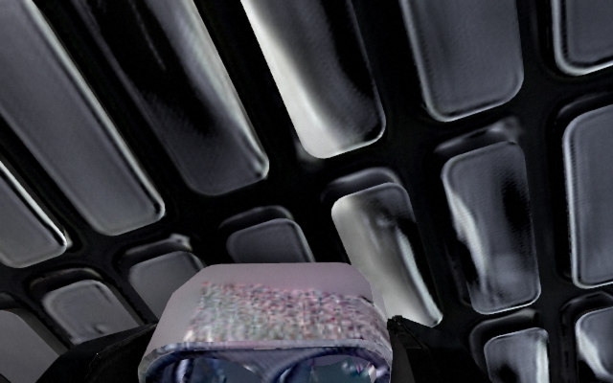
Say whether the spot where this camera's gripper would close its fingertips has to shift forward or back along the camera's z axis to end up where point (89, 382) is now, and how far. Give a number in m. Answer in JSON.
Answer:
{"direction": "back", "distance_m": 0.036}

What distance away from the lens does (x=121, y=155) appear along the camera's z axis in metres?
0.102

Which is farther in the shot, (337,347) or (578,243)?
(578,243)

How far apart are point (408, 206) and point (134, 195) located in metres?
0.073

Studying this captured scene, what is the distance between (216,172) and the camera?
107 mm

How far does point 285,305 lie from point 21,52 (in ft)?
0.264

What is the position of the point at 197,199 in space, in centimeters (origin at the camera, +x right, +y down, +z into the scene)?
(-3.0, 0.2, 11.3)

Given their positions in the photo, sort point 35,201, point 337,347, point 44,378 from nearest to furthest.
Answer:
point 44,378, point 337,347, point 35,201

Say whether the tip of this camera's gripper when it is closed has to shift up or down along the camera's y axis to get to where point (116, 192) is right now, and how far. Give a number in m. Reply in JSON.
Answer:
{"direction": "up", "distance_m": 0.034}

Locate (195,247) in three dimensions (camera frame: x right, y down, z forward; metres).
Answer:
(-0.033, 0.016, 0.121)

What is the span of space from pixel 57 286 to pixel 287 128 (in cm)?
8.9

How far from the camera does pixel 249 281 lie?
10.0 centimetres

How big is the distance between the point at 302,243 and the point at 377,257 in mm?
23

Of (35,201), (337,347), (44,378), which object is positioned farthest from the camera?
(35,201)

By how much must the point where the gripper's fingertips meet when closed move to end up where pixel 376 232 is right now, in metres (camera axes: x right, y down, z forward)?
(0.028, -0.023, 0.013)

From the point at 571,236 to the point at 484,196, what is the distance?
0.032m

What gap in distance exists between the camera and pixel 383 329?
9.1cm

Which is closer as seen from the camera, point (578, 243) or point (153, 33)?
point (153, 33)

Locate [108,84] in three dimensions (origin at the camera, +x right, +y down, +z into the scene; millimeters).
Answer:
(-46, -25, 96)

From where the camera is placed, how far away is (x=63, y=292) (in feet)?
0.407

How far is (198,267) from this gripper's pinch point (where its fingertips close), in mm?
31

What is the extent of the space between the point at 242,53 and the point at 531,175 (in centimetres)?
8.3

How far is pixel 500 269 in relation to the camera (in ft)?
0.411

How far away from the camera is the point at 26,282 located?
0.419 ft

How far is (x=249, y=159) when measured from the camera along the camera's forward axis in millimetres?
105

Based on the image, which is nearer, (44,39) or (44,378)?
(44,378)

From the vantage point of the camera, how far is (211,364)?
0.322 feet
